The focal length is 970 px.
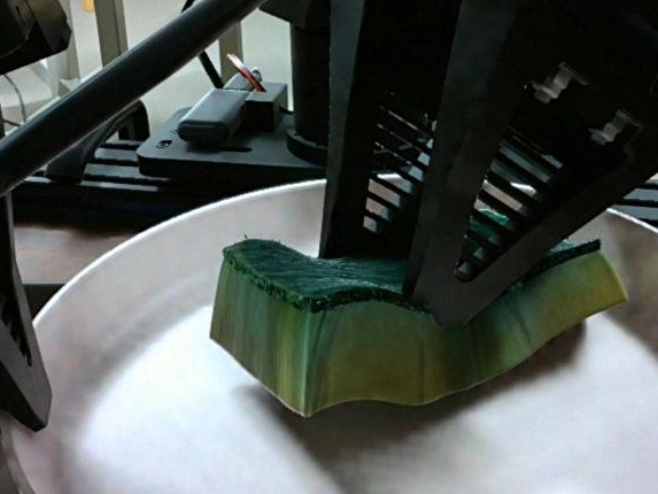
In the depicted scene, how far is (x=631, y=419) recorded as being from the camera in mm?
235

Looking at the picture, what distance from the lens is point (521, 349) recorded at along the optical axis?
243 millimetres

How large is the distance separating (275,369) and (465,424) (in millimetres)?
50

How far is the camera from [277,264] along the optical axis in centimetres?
23.6

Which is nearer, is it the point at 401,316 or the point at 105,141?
the point at 401,316

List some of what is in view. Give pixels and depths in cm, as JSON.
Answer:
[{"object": "green sponge", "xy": [287, 331], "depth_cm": 21.8}]

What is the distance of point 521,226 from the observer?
23.2 cm

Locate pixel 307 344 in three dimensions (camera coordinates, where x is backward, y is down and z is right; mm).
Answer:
(-212, 21, -5)

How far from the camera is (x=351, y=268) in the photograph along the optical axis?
244 millimetres

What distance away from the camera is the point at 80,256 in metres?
0.442

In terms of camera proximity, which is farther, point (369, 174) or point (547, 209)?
point (369, 174)

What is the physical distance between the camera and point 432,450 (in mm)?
229

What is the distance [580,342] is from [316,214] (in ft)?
0.325

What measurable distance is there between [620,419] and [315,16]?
0.717 feet

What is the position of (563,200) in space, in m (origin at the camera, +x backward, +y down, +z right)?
(-0.230, -0.011, 0.056)

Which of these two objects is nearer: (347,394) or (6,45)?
(6,45)

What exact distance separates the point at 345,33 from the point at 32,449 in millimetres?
129

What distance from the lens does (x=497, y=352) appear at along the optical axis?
0.788 ft
